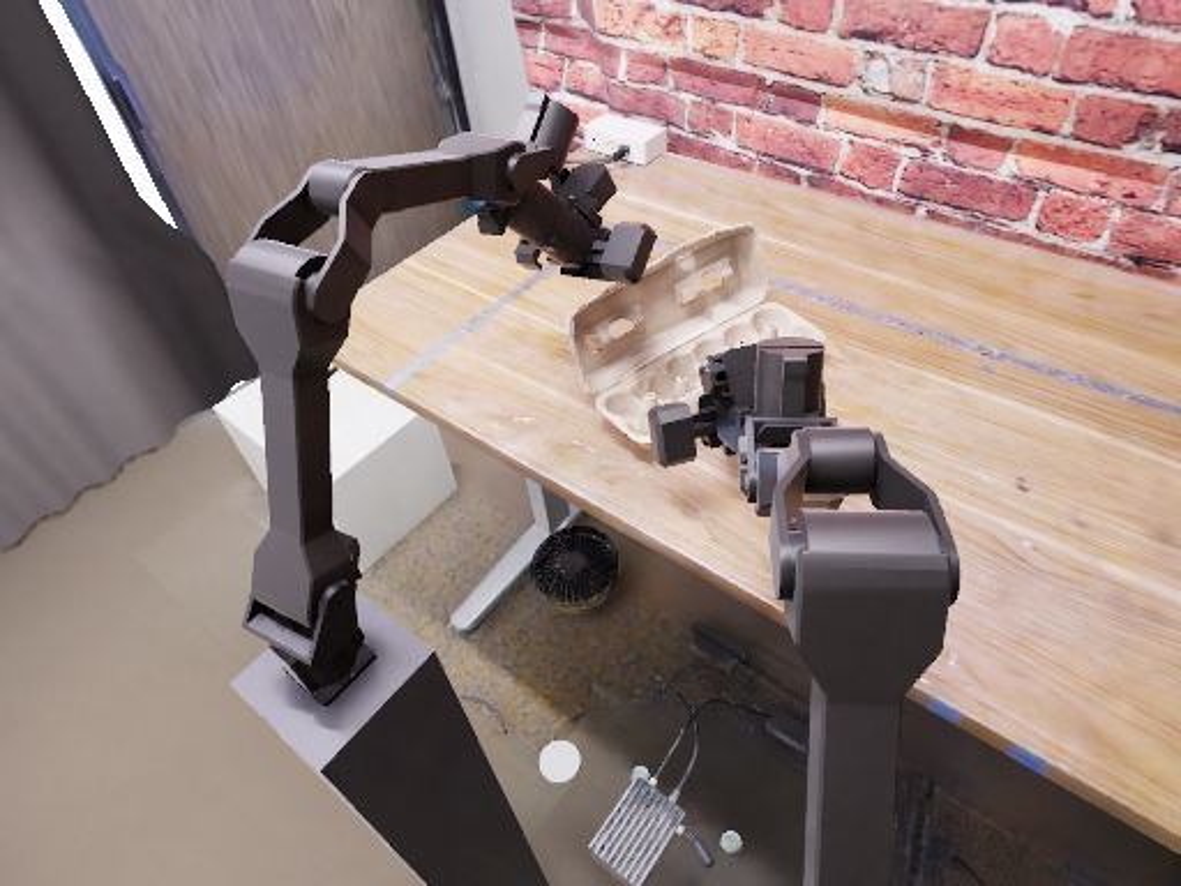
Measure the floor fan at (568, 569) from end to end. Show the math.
Actual size ≈ 21.1 cm
Edge pixels: (530, 569), (620, 569)
Apparent size = 620 - 530 = 90 px
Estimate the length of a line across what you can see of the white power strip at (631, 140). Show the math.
Actual size ≈ 15.8 cm
Edge pixels: (583, 129), (666, 149)
Apparent size = √((666 - 583)² + (149 - 129)²) = 85 px
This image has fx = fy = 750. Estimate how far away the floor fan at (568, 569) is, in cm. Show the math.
Distance = focal length · actual size / apparent size = 750 · 21.1 / 90 = 175.8 cm
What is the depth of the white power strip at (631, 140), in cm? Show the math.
Distance = focal length · actual size / apparent size = 750 · 15.8 / 85 = 139.4 cm
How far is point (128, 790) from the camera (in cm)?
153.3
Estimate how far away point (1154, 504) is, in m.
0.763
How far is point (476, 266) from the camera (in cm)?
117.8
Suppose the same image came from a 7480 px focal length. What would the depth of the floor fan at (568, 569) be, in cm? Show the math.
Distance = focal length · actual size / apparent size = 7480 · 21.1 / 90 = 1753.6 cm
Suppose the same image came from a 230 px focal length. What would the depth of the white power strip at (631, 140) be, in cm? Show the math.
Distance = focal length · actual size / apparent size = 230 · 15.8 / 85 = 42.8 cm
